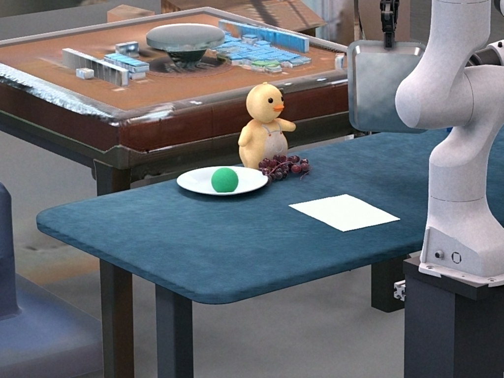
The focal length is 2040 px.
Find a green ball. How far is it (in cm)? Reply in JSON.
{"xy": [221, 184], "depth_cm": 444.3}
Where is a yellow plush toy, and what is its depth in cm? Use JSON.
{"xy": [255, 149], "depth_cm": 461.3}
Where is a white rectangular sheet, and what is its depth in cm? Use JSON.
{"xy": [350, 208], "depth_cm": 437.1}
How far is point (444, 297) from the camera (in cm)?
392.8
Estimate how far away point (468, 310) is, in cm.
393.8
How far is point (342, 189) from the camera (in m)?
4.510
